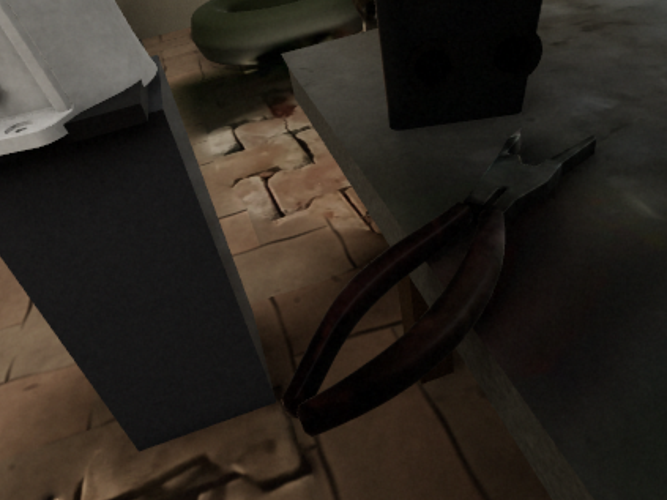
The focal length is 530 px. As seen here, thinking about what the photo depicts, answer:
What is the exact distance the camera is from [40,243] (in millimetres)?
369

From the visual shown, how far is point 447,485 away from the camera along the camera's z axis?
17.00 inches

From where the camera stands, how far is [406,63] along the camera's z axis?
233mm

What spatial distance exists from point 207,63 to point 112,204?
1396 millimetres

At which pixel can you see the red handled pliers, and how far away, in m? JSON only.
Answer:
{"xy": [388, 366], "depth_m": 0.131}

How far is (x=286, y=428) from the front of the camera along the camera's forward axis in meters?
0.504

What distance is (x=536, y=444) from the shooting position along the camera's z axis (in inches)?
5.40

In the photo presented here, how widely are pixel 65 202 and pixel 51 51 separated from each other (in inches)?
3.89

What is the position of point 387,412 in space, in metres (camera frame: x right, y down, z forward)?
(0.051, 0.153, 0.498)

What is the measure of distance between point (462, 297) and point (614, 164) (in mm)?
101

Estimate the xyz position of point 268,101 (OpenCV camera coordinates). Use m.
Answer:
(-0.154, -0.354, 1.262)

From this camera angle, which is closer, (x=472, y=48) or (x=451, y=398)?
(x=472, y=48)

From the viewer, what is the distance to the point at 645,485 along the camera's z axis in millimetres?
109

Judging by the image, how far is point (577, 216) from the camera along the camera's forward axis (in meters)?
0.180

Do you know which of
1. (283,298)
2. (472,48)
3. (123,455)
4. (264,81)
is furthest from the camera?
(264,81)

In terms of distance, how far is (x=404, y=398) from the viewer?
1.666ft

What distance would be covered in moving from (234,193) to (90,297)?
52.8cm

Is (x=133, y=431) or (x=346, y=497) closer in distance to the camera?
(x=346, y=497)
